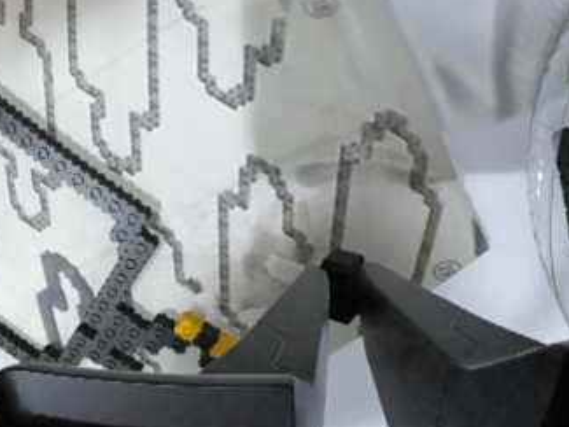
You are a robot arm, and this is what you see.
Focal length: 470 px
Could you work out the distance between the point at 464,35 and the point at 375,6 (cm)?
3.1 cm
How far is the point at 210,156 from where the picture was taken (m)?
0.142 m
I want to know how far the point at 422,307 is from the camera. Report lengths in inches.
3.0 in
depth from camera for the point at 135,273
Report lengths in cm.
15.1 cm
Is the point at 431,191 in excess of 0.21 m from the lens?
no
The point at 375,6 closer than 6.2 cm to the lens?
no
